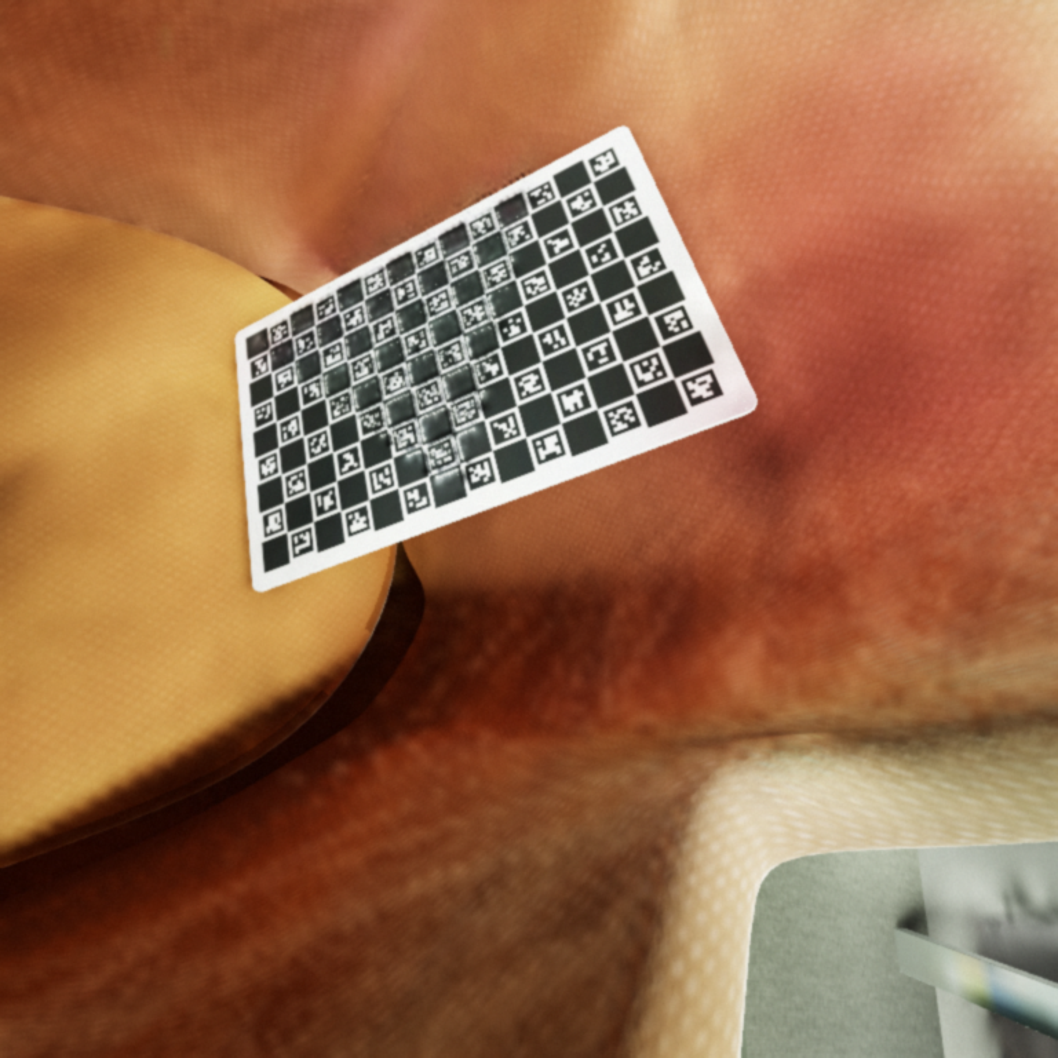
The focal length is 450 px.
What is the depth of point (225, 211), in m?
0.360
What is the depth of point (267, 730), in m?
0.275
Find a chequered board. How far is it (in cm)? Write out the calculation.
Position in the image: (453, 350)
Edges: (245, 478), (694, 265)
Apparent span = √((694 − 245)² + (478 − 265)²) = 497 px
Real span ≈ 29.8 cm
Distance from the camera = focal length × real span ÷ apparent span = 450 × 29.8 ÷ 497 = 27.0 cm
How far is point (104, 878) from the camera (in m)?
0.234
